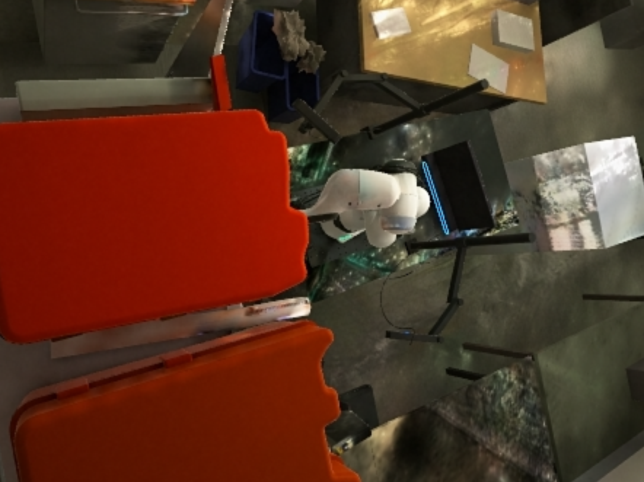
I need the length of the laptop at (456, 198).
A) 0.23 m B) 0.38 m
B
